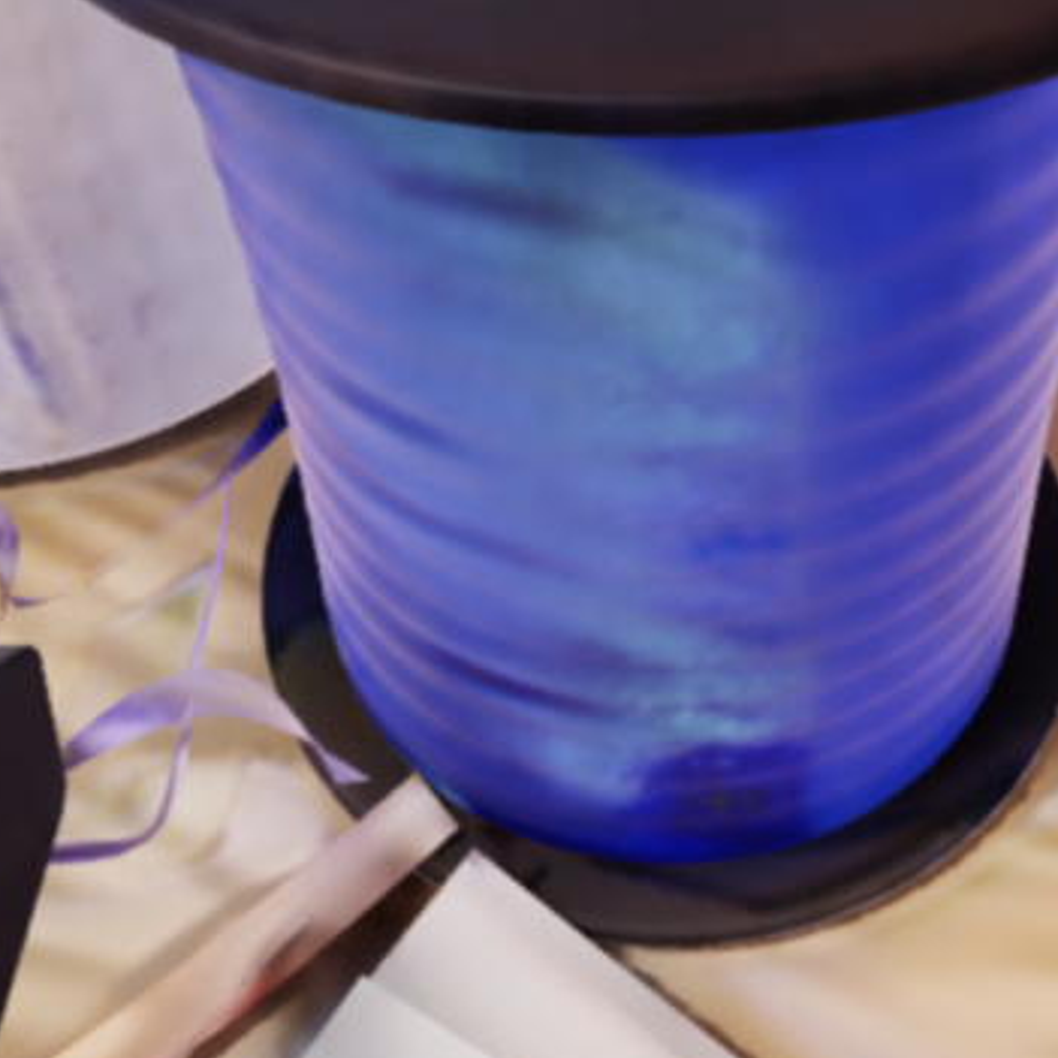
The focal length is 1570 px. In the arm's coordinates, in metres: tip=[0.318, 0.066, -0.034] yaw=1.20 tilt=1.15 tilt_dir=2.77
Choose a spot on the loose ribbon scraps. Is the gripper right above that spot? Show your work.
Loose ribbon scraps: pixel (215, 691)
Spot straight below the gripper: (664, 907)
Gap right in the picture ≈ -0.044 m
Gap up in the picture ≈ 0.020 m
Picture right, in the arm's axes = (cos(yaw), sin(yaw)) = (cos(1.20), sin(1.20)) = (0.362, 0.932)
Picture up, in the arm's axes = (-sin(yaw), cos(yaw)) = (-0.932, 0.362)
Move = gap right * picture right + gap up * picture up = -0.044 * (0.362, 0.932) + 0.020 * (-0.932, 0.362) = (-0.035, -0.034) m
New position = tip + move = (0.318, 0.066) + (-0.035, -0.034) = (0.283, 0.032) m
Distance to move = sqrt((-0.035)^2 + (-0.034)^2) = 0.049 m
Lined up (within 0.02 m)? 0.049 >= 0.02, so no
